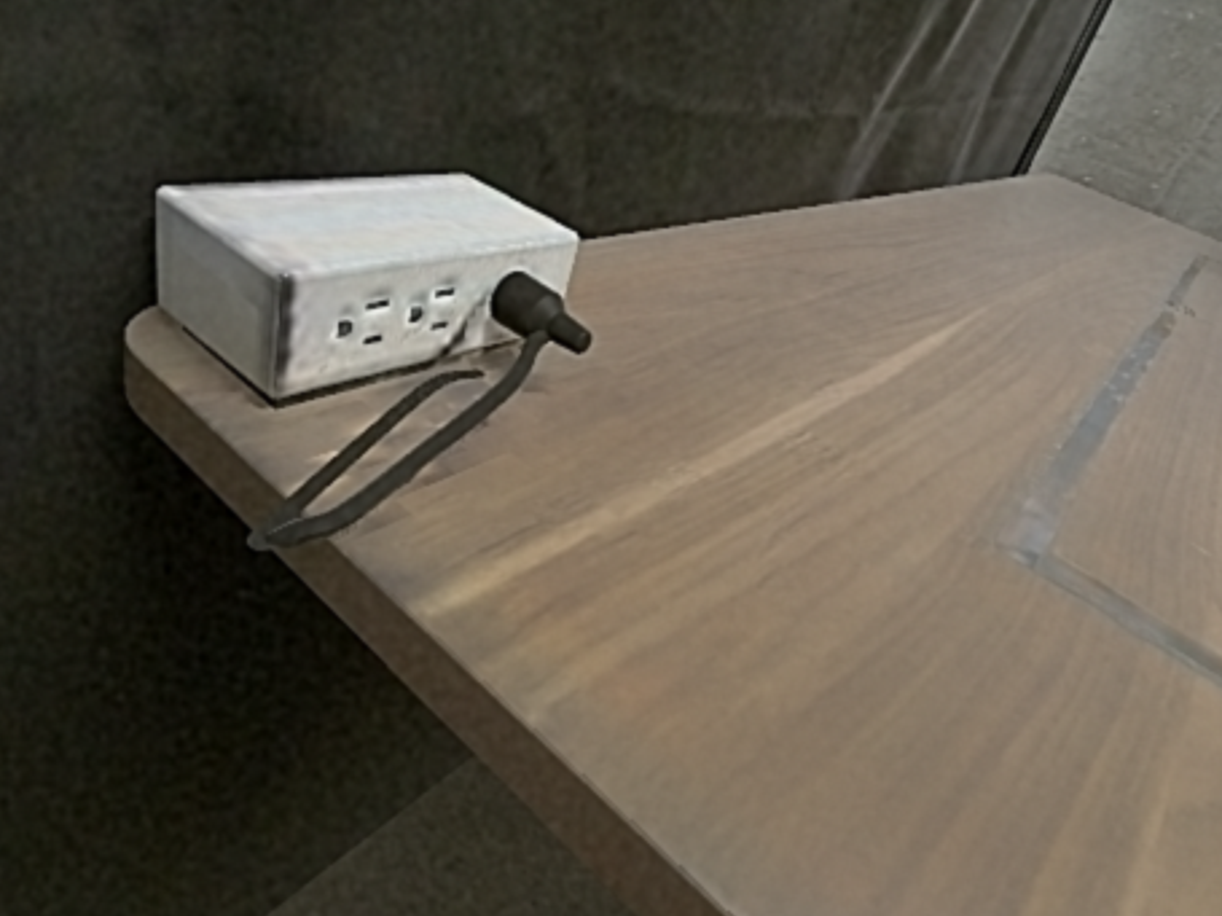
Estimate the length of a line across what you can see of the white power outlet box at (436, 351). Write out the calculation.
Physical size ≈ 12.5 cm
Opposite edges: (226, 367), (593, 340)
Size in pixels = √((593 - 226)² + (367 - 340)²) = 368 px
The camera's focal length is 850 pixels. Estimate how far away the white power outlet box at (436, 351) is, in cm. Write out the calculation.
Depth = focal length × physical size / size in pixels = 850 × 12.5 / 368 = 28.9 cm
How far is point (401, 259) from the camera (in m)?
0.28
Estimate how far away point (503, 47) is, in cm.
35.1
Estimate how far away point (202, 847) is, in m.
0.50
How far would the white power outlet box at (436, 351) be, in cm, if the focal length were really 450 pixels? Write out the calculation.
Depth = focal length × physical size / size in pixels = 450 × 12.5 / 368 = 15.3 cm
